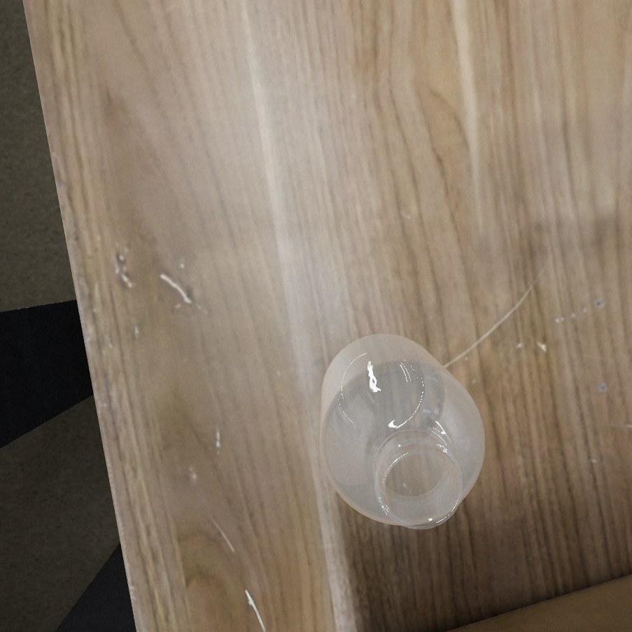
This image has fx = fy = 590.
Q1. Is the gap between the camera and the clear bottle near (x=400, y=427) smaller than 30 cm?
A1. yes

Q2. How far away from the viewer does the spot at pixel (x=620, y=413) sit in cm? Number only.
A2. 31.3

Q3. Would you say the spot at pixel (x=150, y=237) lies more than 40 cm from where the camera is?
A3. no

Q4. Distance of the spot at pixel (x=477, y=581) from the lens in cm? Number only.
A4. 32.4

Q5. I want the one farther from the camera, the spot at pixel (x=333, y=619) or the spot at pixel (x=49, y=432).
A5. spot at pixel (x=49, y=432)

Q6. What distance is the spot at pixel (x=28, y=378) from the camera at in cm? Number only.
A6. 70.6

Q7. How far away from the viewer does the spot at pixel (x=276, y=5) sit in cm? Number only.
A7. 29.6

